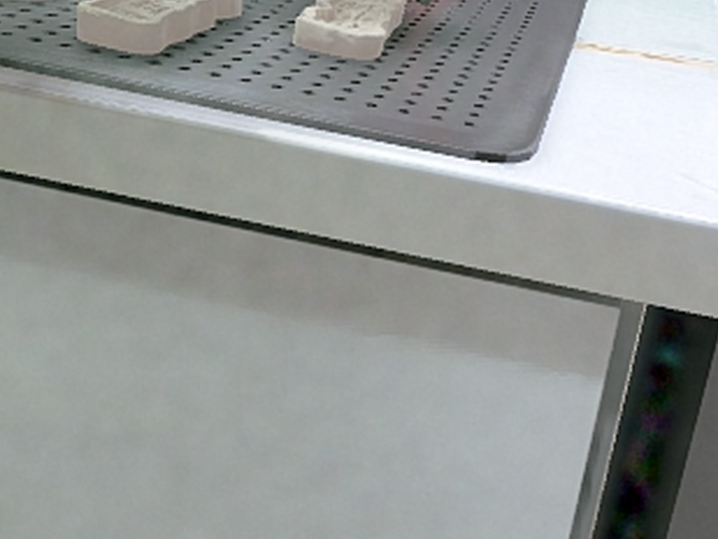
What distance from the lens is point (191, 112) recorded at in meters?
0.430

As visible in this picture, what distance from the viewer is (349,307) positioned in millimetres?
493

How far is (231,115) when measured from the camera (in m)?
0.433

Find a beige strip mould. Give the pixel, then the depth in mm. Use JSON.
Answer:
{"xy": [372, 12], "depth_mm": 556}

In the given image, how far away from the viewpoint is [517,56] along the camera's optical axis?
0.550 m

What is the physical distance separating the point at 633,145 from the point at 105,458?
276mm

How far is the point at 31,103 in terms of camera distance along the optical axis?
435 millimetres

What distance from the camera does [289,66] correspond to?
1.600 feet

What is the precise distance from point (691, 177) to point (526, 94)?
8.9 cm

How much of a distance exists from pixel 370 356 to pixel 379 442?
4.1cm

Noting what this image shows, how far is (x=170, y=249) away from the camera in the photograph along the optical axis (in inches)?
19.73

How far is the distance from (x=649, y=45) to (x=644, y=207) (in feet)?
0.818

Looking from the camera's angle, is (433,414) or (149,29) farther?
(433,414)

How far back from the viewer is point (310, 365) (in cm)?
50.9

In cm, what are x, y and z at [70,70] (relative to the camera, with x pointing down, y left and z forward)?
(-7.6, 10.9, 44.5)

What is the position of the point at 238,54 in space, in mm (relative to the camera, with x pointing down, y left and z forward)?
(-91, 51, 494)
